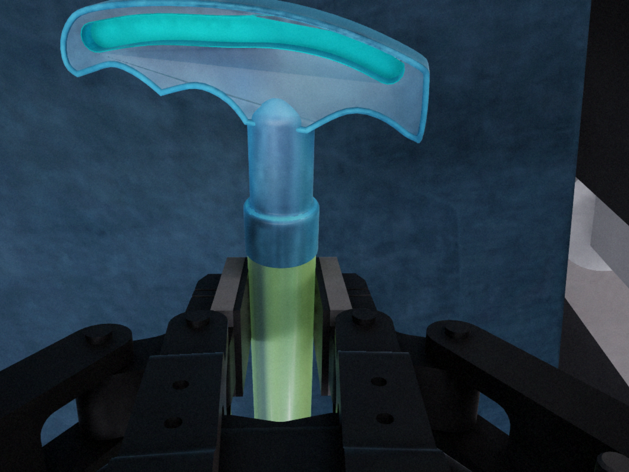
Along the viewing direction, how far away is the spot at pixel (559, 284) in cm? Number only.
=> 27.2
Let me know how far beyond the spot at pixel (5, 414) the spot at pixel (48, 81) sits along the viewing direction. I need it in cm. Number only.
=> 12.8
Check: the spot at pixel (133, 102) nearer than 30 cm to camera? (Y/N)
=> Y.
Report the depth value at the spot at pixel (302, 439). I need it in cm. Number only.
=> 8.0
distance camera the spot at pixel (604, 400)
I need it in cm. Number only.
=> 8.9
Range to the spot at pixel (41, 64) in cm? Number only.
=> 20.8
